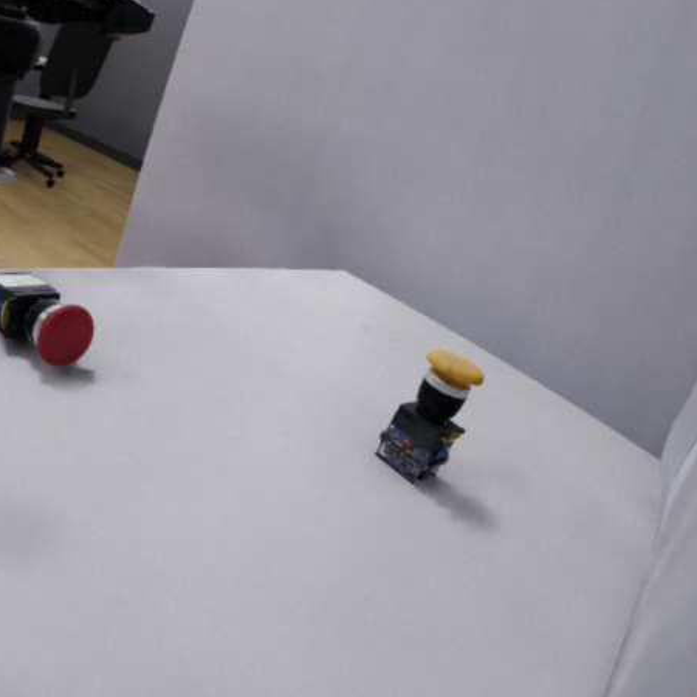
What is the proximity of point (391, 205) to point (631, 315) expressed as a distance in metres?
0.324

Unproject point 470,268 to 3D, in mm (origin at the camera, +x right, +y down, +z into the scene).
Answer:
(147, -94, 763)

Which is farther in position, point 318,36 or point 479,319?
point 318,36

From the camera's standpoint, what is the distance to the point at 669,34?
23.86 inches

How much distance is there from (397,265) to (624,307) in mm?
287

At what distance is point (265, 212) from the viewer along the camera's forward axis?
906mm

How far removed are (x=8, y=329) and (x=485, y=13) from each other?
0.661 metres

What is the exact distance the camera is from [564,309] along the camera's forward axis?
710mm

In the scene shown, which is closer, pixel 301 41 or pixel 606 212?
pixel 606 212

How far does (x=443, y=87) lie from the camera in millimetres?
752

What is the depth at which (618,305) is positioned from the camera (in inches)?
26.67

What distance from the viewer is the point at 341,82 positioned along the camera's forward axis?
2.695ft

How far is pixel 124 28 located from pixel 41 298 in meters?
0.312

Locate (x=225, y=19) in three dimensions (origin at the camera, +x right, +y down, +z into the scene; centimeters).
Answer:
(-17.2, -51.6, 90.6)

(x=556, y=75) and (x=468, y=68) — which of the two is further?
(x=468, y=68)

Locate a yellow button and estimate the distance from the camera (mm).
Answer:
[405, 449], 391 mm

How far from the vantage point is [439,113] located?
0.759 metres

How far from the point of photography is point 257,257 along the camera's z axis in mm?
921
